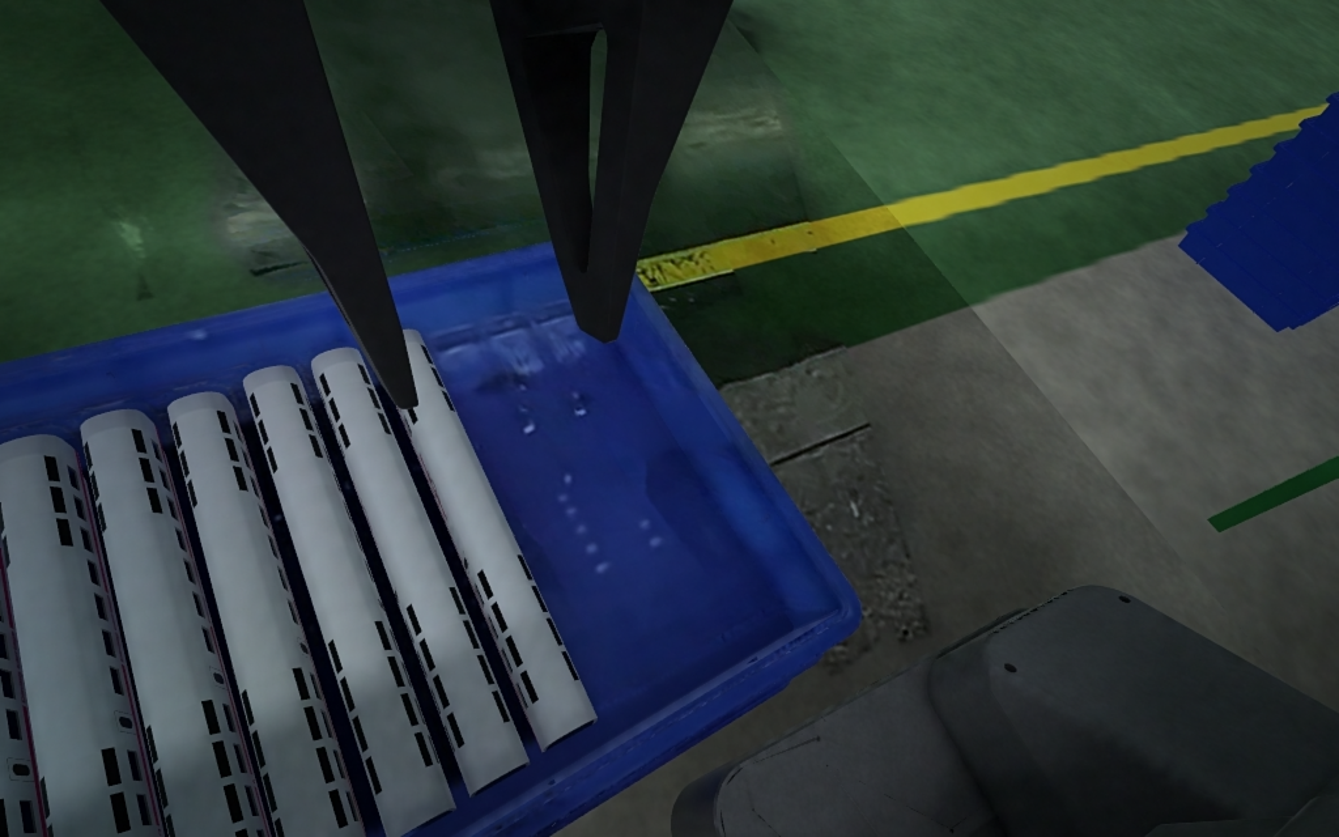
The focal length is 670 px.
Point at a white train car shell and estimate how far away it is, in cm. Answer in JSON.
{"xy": [552, 716], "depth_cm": 37.0}
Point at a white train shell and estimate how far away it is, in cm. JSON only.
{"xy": [141, 582], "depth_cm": 35.9}
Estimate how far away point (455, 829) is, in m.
0.36
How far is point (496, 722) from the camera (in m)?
0.36
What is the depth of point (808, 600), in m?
0.44
